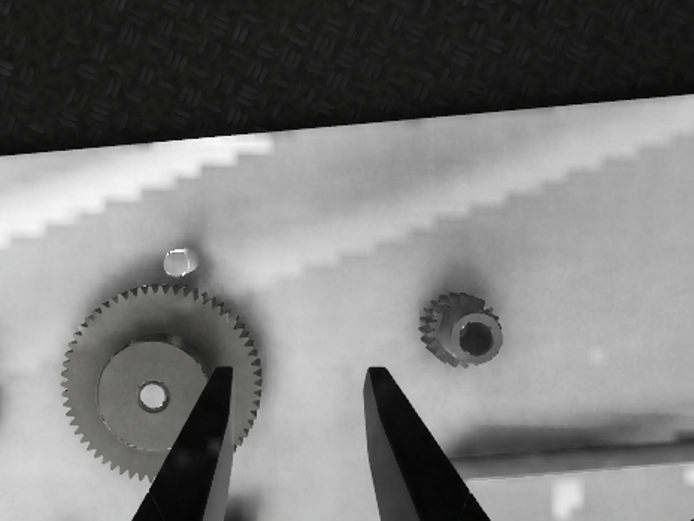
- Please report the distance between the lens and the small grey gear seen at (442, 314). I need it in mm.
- Looks like 171 millimetres.
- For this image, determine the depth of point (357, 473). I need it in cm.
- Somewhere near 18.1 centimetres.
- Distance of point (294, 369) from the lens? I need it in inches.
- About 6.9 inches.
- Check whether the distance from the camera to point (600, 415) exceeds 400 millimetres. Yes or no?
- No
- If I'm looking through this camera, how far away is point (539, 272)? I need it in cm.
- Point (539, 272) sits about 18.5 centimetres away.
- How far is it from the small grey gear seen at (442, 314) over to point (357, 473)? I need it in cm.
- That's roughly 6.1 centimetres.
